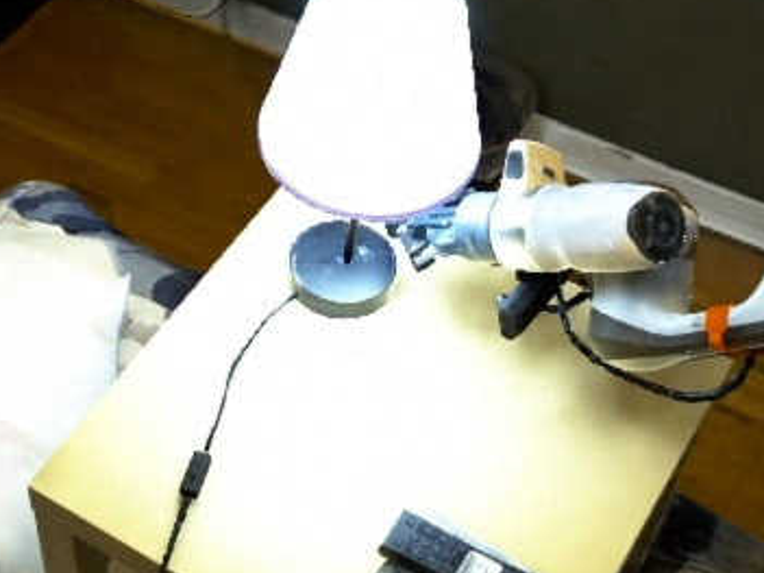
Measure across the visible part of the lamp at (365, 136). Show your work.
True span ≈ 21.6 cm
Endpoints: (259, 148), (478, 125)
Span in pixels = sqrt((478 - 259)^2 + (148 - 125)^2) = 220 px
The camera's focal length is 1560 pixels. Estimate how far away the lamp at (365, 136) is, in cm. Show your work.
Depth = focal length * true span / span in pixels = 1560 * 21.6 / 220 = 153.2 cm
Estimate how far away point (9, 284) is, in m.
2.136
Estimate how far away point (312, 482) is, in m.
1.606
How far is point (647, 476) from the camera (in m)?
1.620
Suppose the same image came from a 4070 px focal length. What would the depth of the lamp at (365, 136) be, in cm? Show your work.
Depth = focal length * true span / span in pixels = 4070 * 21.6 / 220 = 399.6 cm
